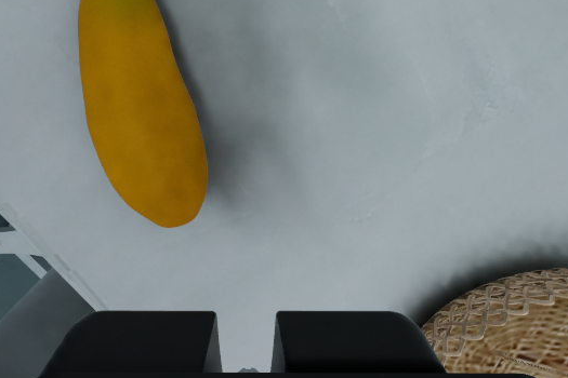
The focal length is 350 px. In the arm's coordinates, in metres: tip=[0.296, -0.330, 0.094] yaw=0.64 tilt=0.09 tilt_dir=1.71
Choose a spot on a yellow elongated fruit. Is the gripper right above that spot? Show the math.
Yellow elongated fruit: at (136, 143)
Going straight down, the gripper lands at: (242, 250)
Gap right in the image ≈ -0.053 m
Gap up in the image ≈ 0.089 m
Image right, in the arm's axes = (cos(yaw), sin(yaw)) = (cos(0.64), sin(0.64)) = (0.802, 0.597)
Image up, in the arm's axes = (-sin(yaw), cos(yaw)) = (-0.597, 0.802)
Move = gap right * image right + gap up * image up = -0.053 * (0.802, 0.597) + 0.089 * (-0.597, 0.802) = (-0.096, 0.040) m
Target = tip + move = (0.296, -0.330) + (-0.096, 0.040) = (0.200, -0.290) m
Length of the move = sqrt((-0.096)^2 + 0.040^2) = 0.104 m
Lined up (within 0.02 m)? 0.104 >= 0.02, so no
